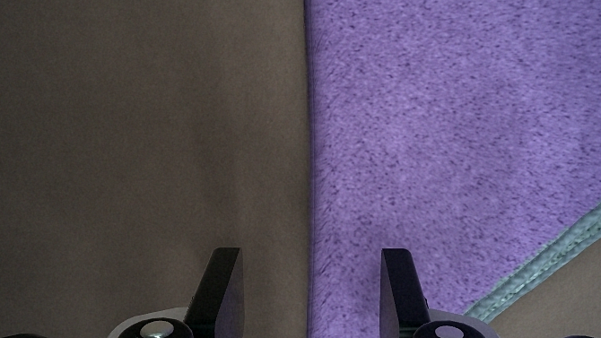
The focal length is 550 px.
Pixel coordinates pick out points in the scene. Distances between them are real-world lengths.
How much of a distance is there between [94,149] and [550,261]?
0.120m

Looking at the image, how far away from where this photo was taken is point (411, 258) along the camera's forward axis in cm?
12.2

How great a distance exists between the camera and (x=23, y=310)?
155mm

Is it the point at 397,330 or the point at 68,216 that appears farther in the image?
the point at 68,216

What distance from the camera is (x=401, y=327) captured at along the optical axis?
0.307ft

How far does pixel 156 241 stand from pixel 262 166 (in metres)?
0.035

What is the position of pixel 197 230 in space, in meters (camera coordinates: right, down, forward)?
(-0.027, 0.016, 0.146)

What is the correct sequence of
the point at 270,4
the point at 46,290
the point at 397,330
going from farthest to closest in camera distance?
the point at 46,290, the point at 270,4, the point at 397,330

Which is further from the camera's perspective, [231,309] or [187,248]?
[187,248]

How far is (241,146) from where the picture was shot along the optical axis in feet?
0.461

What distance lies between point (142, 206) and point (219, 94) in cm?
3.6

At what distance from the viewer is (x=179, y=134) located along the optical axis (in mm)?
140

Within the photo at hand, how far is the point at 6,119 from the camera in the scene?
0.463ft

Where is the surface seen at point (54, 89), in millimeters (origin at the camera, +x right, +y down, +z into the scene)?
(-61, -20, 139)

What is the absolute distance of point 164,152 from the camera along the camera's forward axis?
142mm

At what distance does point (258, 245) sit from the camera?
14.7 cm

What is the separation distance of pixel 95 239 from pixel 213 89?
0.170 feet

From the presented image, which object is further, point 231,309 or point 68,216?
point 68,216

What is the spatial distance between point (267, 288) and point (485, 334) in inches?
2.69

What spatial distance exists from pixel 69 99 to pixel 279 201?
0.191 feet

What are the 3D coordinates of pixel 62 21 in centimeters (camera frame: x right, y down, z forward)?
(-5.7, -3.5, 13.5)

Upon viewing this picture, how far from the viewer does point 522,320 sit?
150 mm

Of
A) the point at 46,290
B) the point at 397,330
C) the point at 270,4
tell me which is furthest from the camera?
the point at 46,290
